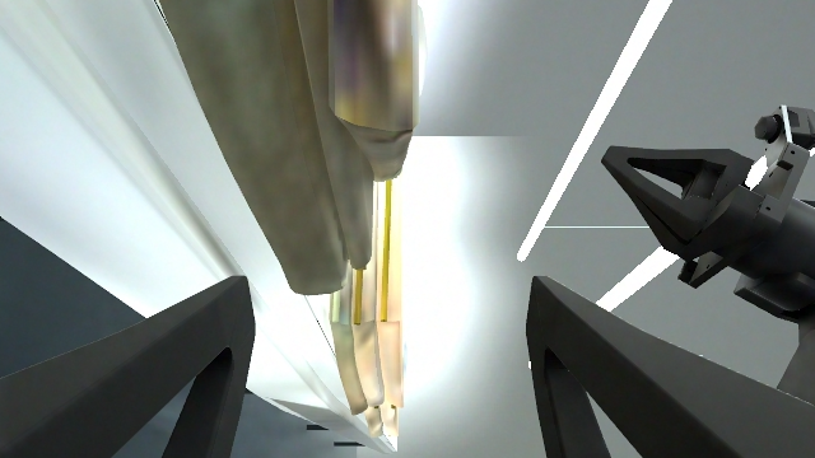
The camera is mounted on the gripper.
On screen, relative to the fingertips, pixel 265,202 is higher.
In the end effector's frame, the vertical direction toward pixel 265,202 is down.
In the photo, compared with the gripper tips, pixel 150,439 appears lower.
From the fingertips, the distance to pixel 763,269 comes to 324mm.
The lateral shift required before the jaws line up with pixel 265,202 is 83mm to the left.
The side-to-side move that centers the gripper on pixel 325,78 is 36mm to the left.
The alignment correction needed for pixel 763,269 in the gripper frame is 224mm to the right and 127mm down.
